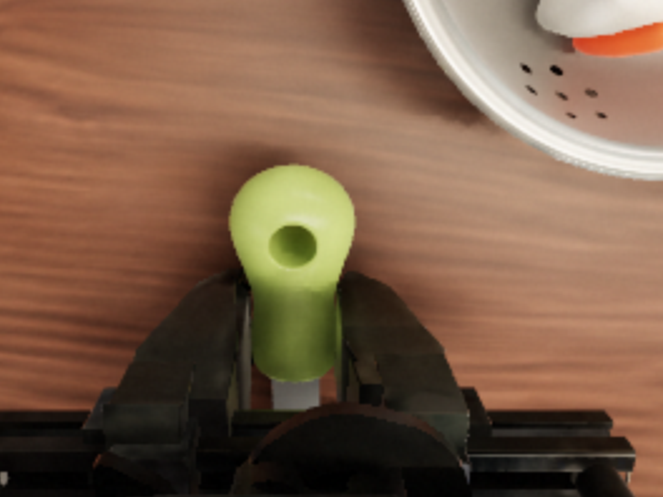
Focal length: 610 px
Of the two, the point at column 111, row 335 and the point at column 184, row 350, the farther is the point at column 111, row 335.
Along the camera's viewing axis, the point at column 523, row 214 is 5.6 inches out.
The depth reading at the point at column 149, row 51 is 4.9 inches.
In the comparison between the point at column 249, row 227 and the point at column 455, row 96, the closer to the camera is the point at column 249, row 227.
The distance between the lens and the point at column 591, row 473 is 3.6 inches.
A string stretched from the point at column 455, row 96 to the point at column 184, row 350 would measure 3.0 inches.
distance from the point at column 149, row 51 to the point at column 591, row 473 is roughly 4.3 inches
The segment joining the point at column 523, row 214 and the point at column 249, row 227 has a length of 2.6 inches.
